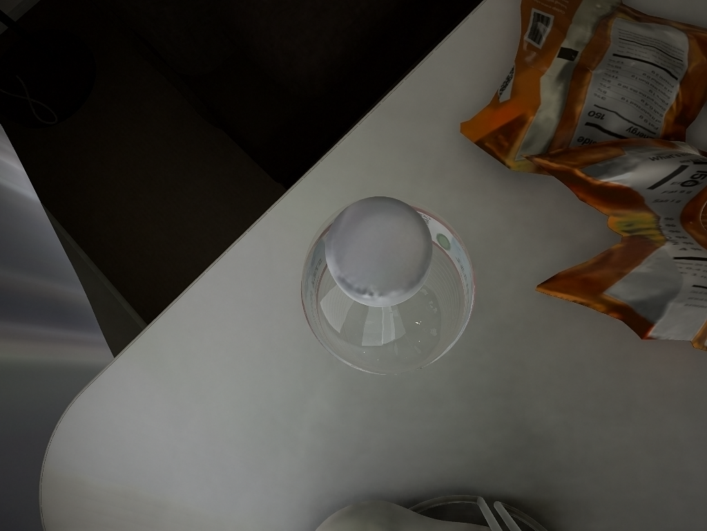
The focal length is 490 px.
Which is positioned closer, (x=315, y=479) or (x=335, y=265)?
(x=335, y=265)

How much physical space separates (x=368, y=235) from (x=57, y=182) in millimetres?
1352

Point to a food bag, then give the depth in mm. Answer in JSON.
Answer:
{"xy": [674, 194], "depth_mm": 254}

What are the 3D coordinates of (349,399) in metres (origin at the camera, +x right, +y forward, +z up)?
(-0.003, 0.306, -0.085)

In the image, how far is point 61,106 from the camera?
124.9 centimetres

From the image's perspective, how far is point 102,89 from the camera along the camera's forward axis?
1.28 metres

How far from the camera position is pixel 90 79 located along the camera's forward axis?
126.4cm

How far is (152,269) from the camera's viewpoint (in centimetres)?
114.8

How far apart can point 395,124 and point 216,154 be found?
943 mm

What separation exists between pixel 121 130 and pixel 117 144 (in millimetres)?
40

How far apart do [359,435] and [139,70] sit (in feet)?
4.22

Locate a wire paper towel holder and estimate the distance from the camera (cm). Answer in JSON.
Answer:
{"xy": [421, 507], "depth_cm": 27.9}

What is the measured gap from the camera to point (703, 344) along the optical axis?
0.801 feet

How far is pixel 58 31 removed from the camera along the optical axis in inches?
51.32

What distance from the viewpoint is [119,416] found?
0.32 metres

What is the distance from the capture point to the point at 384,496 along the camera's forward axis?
11.48 inches

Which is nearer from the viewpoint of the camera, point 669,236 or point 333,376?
point 669,236

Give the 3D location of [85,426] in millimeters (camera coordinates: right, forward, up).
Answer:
(-178, 322, -107)

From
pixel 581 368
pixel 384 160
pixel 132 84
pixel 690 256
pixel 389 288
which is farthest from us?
pixel 132 84
